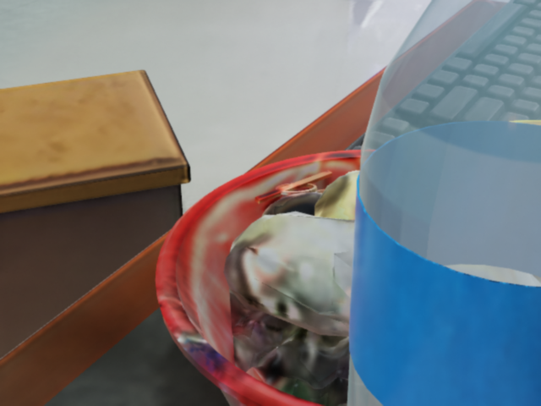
What's the depth of the surface at (x=193, y=201) in this frame? 150.8 centimeters
Distance of the surface at (x=172, y=205) from the lens? 100.9 centimeters
Measure how much further back the surface at (x=194, y=256) is relative to the surface at (x=406, y=359). 18.1 centimeters
Quick check: how far is the surface at (x=24, y=299) from the surface at (x=194, y=256)? 72.3 centimeters
Measure how far the surface at (x=172, y=205) and the surface at (x=141, y=241) are from each other. 5.9 centimeters
Tell me how far into the scene the surface at (x=124, y=273) sits, measured from the camera. 41.7 centimeters
what depth is the surface at (x=141, y=241) at 102.3 centimeters
